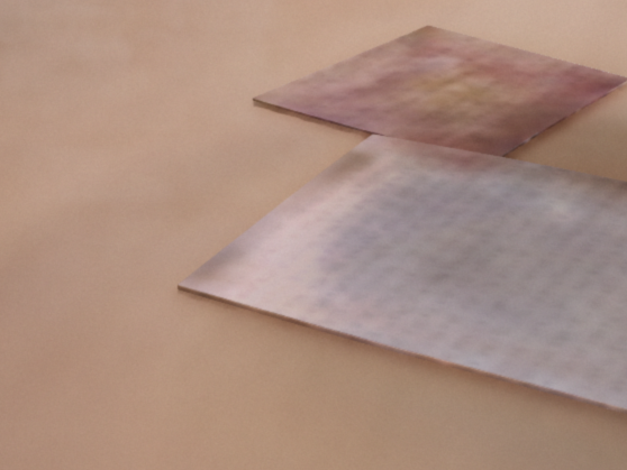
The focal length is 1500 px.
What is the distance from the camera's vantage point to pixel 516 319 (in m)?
0.299

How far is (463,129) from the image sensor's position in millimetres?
384

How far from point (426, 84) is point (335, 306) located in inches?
4.79

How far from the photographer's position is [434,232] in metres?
0.335

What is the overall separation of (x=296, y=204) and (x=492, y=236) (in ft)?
0.160

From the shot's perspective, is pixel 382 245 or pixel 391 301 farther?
pixel 382 245

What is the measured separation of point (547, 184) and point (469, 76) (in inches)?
2.84

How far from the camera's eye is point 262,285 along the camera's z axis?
31.8 cm

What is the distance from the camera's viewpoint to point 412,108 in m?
0.399

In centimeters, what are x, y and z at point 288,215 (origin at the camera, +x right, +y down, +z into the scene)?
(-0.6, -0.4, 34.6)

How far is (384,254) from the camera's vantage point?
327 millimetres

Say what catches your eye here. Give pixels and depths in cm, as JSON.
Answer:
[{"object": "pinkish brown paper slip", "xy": [479, 101], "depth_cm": 40.0}, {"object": "small grey-white paper slip", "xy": [596, 259], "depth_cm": 31.9}]

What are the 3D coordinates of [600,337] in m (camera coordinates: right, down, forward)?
(0.056, 0.020, 0.292)

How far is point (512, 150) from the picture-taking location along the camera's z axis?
37.2 cm

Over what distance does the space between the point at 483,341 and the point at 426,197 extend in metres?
0.065

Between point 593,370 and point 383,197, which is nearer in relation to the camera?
point 593,370

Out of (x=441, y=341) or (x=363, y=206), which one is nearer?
(x=441, y=341)

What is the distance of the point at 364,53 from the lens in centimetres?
43.7
